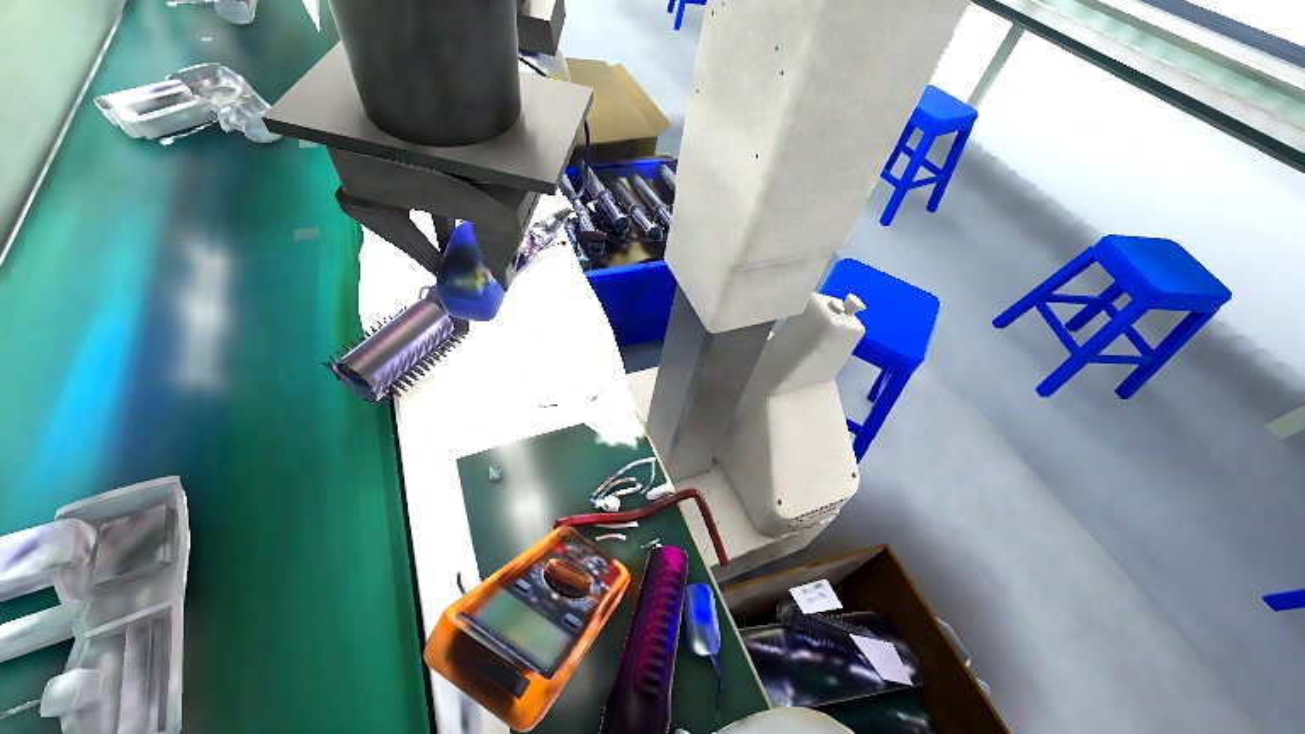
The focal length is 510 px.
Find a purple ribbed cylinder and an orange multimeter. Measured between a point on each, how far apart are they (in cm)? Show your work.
Purple ribbed cylinder: at (644, 639), depth ≈ 43.7 cm
Orange multimeter: at (520, 610), depth ≈ 36.2 cm
Gap in the image plane ≈ 10.5 cm
Depth gap = 43.7 − 36.2 = 7.5 cm
Distance = √(gap in the image plane² + depth gap²) = √(10.5² + 7.5²) = 12.9 cm
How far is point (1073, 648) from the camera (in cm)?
124.6
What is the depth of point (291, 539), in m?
0.51
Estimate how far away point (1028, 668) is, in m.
1.20
